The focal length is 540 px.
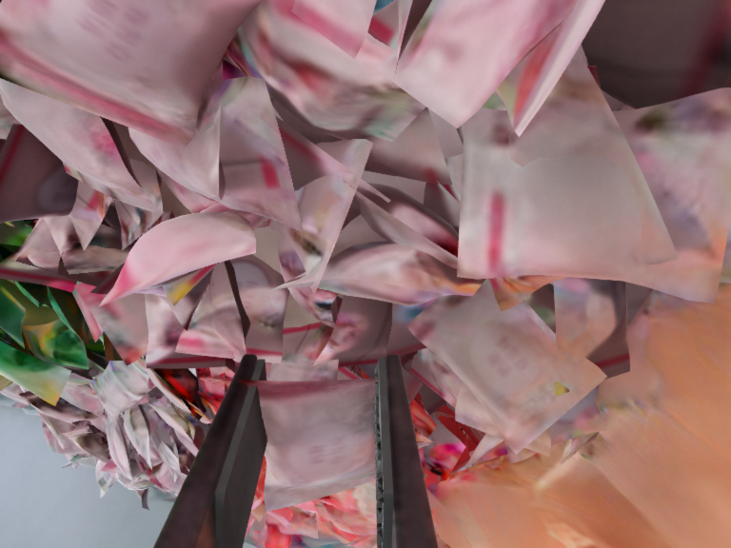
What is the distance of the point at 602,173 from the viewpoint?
0.360 ft

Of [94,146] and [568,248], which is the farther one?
[94,146]

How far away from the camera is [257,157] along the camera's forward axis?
133 mm

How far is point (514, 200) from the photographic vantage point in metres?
0.120

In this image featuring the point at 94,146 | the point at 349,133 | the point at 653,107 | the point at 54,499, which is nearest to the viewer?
the point at 653,107

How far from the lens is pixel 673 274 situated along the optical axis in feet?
0.373

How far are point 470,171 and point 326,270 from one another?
0.148 ft

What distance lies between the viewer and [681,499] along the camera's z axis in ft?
0.713

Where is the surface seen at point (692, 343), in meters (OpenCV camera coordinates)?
(0.109, 0.023, 0.180)

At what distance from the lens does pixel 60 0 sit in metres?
0.101

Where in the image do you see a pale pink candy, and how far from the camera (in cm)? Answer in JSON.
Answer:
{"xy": [304, 443], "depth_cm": 15.2}

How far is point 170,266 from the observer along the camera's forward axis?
5.42 inches

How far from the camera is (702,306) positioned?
0.173 meters

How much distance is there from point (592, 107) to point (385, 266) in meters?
0.060

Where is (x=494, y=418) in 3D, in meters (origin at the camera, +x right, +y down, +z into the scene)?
(0.044, 0.049, 0.183)

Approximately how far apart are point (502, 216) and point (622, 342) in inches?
3.81

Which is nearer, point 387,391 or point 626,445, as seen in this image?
point 387,391

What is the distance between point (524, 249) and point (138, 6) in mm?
93
